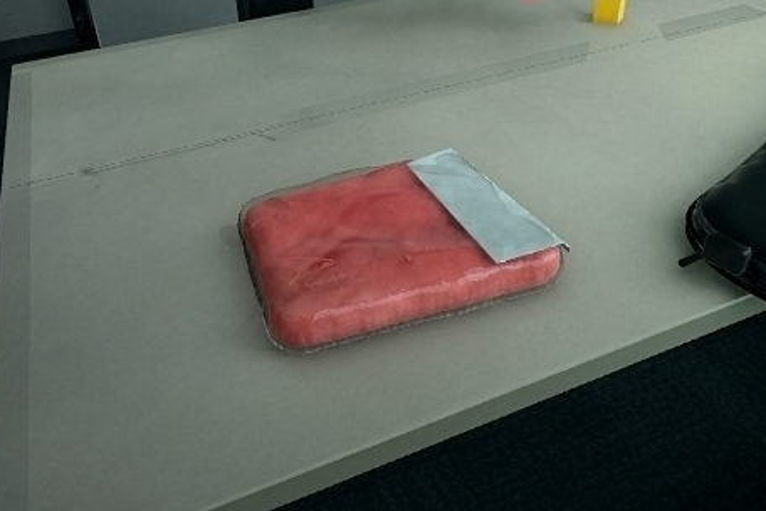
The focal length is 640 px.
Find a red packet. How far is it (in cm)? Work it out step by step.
Position in the image: (320, 261)
Edges: (252, 281), (525, 210)
Size in pixels = √((525 − 252)² + (281 − 210)²) = 282 px
True size ≈ 20.4 cm
Depth = focal length × true size / size in pixels = 640 × 20.4 / 282 = 46.3 cm
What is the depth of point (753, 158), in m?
0.516
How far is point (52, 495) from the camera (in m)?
0.337
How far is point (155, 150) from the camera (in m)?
0.667
